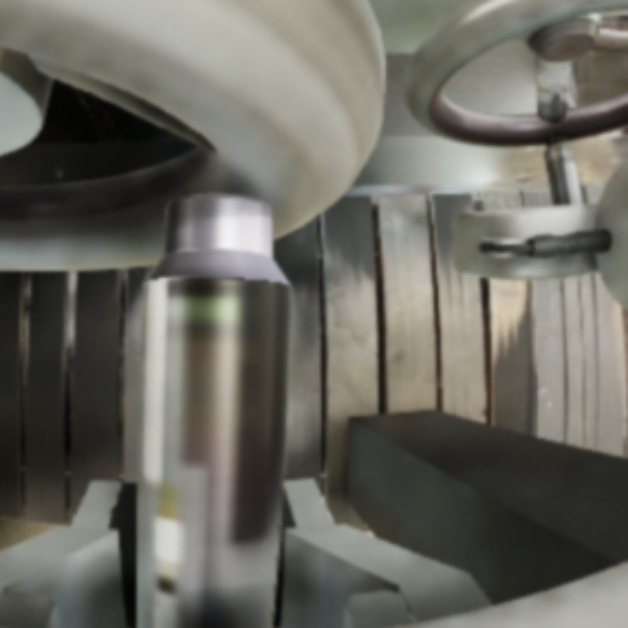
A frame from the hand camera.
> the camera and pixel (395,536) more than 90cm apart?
nope
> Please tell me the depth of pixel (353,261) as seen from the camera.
91.2cm
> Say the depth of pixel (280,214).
6.3cm
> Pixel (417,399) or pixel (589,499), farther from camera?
pixel (417,399)
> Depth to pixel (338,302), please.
90.5cm
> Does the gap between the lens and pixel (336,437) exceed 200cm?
nope
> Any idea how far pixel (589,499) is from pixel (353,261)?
61.1cm
